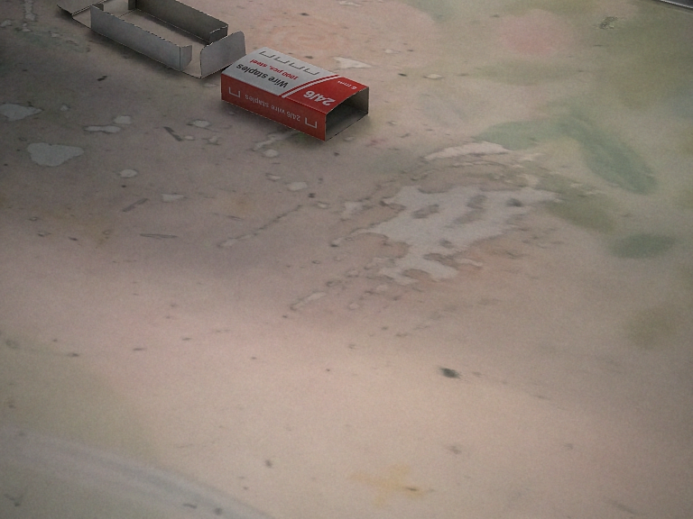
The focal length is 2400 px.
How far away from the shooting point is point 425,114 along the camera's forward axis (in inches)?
37.59

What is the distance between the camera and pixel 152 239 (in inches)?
34.04

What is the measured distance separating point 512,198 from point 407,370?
12.3cm

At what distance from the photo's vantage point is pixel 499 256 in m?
0.87

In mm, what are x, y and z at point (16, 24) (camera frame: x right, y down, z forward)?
(-137, -98, 997)

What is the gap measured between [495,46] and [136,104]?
160mm

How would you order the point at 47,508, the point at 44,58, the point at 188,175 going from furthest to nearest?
the point at 44,58, the point at 188,175, the point at 47,508

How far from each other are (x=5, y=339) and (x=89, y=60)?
0.20 metres

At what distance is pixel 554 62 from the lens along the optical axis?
1.00 metres

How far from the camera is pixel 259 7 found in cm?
102.4

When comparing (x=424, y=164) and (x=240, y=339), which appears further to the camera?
(x=424, y=164)

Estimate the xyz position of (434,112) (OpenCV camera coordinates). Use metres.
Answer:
(0.035, -0.059, 0.957)

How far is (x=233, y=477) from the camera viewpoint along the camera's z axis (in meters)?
0.75

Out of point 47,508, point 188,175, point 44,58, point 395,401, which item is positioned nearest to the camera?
point 47,508

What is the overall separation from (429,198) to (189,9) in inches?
6.17

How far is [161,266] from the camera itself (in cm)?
85.0

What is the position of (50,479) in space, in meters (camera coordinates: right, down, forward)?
(-0.092, 0.068, 0.745)

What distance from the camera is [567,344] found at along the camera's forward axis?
825 millimetres

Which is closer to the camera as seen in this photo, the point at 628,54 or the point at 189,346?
the point at 189,346

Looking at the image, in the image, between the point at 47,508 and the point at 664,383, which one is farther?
the point at 664,383

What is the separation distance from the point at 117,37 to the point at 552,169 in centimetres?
19.3

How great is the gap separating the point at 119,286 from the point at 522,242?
0.15 metres

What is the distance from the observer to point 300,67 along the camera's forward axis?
95.2cm
